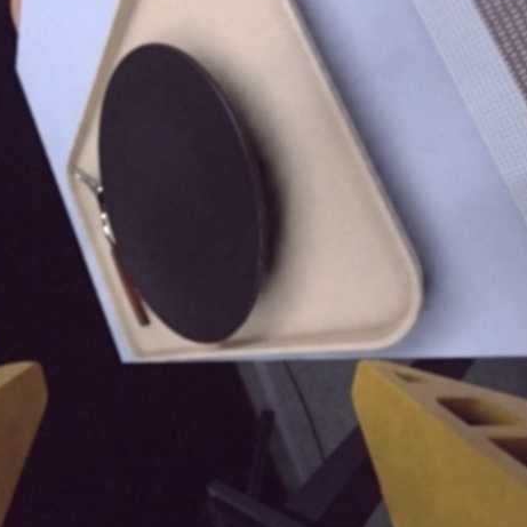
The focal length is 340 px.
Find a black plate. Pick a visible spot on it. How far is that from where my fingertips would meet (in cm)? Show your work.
Where the fingertips would meet: pixel (200, 377), depth ≈ 9.0 cm
Black plate: pixel (205, 185), depth ≈ 21.7 cm
Ahead = object depth - fingertip depth = 21.7 - 9.0 = 12.7 cm
Right of the fingertips ≈ -0.6 cm
Down from the fingertips ≈ -7.1 cm
Total distance = √(ahead² + right² + down²) = √(12.7² + (-0.6)² + (-7.1)²) = 14.6 cm
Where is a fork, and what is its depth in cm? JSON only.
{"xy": [136, 309], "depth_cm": 36.8}
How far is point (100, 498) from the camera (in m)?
1.134
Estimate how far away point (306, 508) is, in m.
0.316
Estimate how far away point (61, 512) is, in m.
1.070
